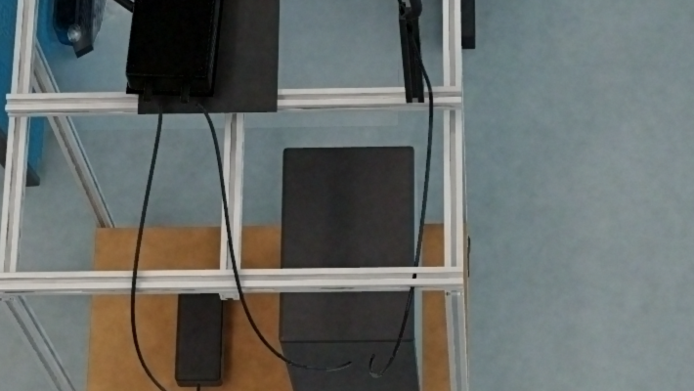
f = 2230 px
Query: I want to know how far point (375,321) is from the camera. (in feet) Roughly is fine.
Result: roughly 9 feet
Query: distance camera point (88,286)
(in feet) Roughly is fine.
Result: roughly 8 feet
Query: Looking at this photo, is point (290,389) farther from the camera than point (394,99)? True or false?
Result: true
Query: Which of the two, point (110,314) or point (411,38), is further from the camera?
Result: point (110,314)
